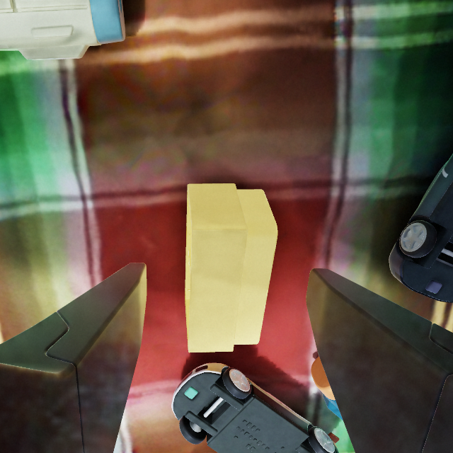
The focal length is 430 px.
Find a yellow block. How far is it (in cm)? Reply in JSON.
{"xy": [237, 249], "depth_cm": 10.3}
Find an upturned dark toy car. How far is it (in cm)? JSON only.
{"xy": [451, 250], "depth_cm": 11.9}
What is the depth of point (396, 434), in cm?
7.1
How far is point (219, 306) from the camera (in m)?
0.114
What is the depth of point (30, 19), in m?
0.090
